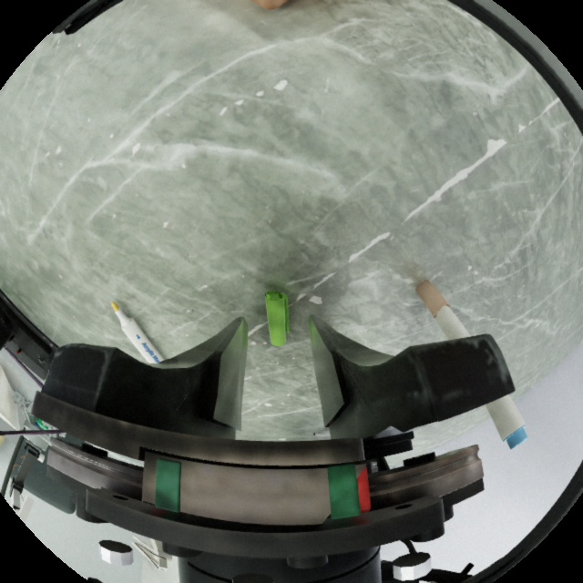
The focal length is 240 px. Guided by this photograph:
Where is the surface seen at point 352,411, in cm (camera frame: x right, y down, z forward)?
(1.9, 3.8, 6.9)

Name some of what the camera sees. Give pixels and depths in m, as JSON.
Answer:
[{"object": "brown pen cap", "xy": [434, 298], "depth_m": 0.139}, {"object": "green pen cap", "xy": [279, 308], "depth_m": 0.149}, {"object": "white pen", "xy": [147, 351], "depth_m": 0.171}]

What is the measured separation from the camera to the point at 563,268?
0.508 ft

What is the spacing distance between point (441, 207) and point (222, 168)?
13.0 centimetres

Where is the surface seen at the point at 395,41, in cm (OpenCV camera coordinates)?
(5.4, -13.0, 7.0)

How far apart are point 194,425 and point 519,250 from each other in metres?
0.25

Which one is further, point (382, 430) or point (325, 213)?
point (325, 213)

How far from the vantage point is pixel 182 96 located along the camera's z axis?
0.09 metres

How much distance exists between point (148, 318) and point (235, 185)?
12.0cm

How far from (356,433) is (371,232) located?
109 millimetres

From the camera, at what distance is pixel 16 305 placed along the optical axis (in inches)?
5.93

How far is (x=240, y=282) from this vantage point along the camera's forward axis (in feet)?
0.49

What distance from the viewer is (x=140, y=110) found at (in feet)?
0.28

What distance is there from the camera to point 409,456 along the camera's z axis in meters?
0.45

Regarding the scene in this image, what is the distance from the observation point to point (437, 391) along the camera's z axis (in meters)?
0.03

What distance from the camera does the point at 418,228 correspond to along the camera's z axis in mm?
134

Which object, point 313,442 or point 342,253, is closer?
point 313,442

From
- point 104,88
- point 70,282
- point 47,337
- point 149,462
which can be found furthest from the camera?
point 47,337
